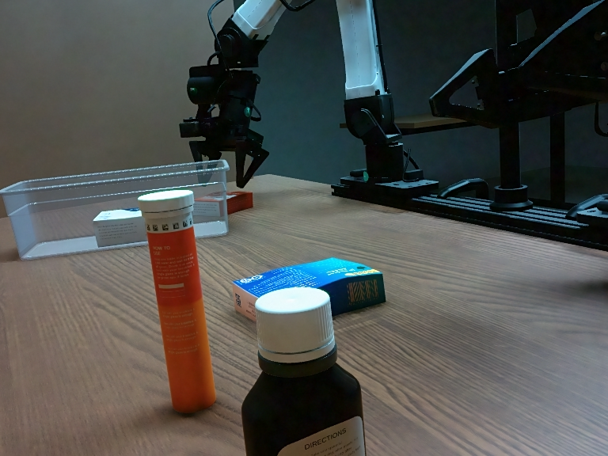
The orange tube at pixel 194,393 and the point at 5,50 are 1095 mm apart.
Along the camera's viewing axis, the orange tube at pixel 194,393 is 381 mm out.
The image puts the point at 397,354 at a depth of 441 mm.
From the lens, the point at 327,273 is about 546 mm away.
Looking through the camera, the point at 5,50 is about 1224 mm away.
